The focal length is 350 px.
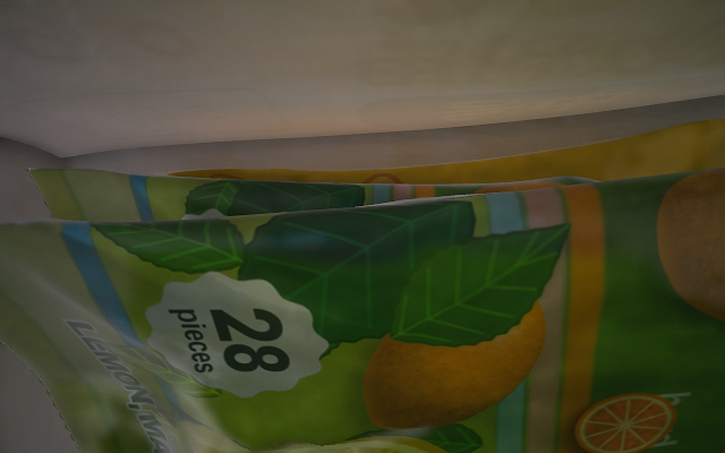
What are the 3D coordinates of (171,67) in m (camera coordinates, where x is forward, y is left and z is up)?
(0.064, 0.035, 0.029)

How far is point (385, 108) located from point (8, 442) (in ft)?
0.435

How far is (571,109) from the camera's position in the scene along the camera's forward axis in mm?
95

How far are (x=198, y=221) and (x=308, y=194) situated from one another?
2.9 cm

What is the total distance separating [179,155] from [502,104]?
0.096 m

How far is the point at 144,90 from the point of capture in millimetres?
74

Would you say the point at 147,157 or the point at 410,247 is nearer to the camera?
the point at 410,247

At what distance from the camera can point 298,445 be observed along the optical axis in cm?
4.5

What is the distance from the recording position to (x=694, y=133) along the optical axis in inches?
3.13

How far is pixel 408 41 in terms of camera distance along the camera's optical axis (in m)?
0.054

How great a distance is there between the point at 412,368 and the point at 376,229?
18 millimetres

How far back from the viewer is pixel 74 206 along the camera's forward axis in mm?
74

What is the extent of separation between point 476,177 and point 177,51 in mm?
65

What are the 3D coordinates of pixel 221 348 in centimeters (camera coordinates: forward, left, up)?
(4.4, 1.7, -1.5)

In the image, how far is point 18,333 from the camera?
2.01 inches

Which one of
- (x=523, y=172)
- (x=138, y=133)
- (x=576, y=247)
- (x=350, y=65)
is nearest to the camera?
(x=576, y=247)

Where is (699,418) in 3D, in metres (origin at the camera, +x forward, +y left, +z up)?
(0.043, -0.041, -0.023)

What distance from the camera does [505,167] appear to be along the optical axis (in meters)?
0.082

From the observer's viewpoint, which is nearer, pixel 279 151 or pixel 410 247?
pixel 410 247

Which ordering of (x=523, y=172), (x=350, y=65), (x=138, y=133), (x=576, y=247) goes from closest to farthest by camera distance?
(x=576, y=247)
(x=350, y=65)
(x=523, y=172)
(x=138, y=133)

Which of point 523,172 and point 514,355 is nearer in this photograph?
point 514,355

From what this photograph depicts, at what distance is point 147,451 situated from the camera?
6.3 centimetres
